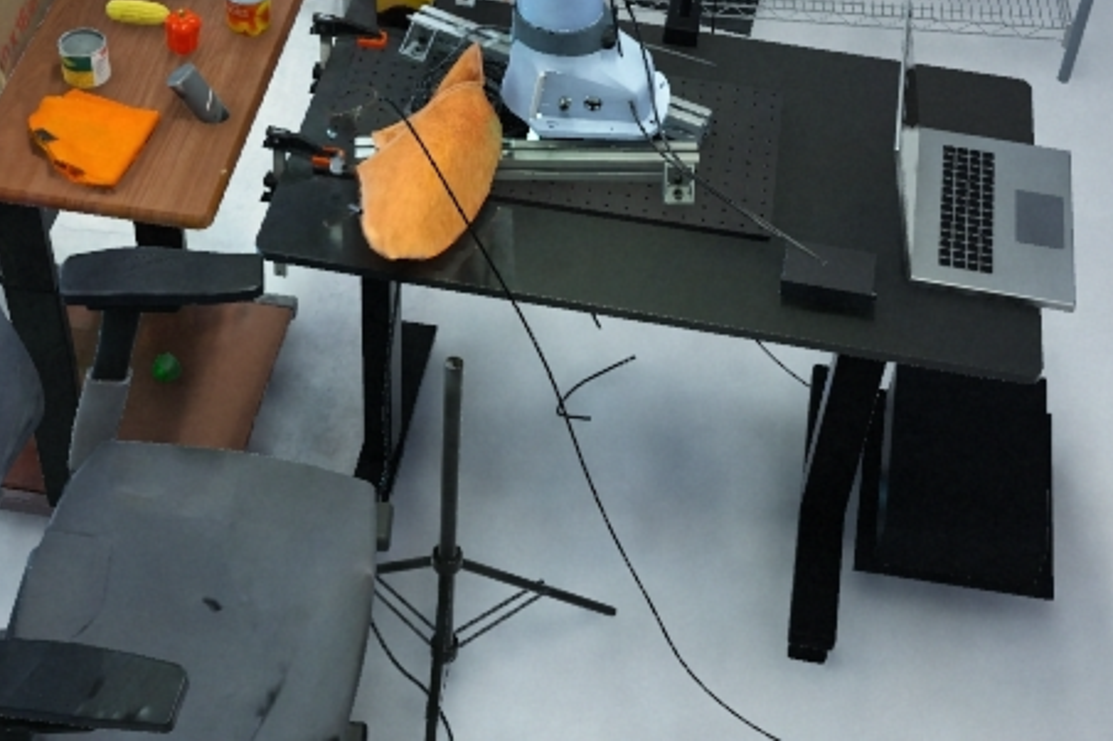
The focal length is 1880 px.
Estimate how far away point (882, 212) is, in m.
2.483
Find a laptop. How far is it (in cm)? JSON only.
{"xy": [1008, 188], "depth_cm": 250.9}
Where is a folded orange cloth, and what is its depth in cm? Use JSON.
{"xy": [80, 153], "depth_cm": 246.1}
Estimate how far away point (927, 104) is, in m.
2.651
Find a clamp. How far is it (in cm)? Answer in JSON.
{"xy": [323, 25], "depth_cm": 265.9}
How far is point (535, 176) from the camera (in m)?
2.470
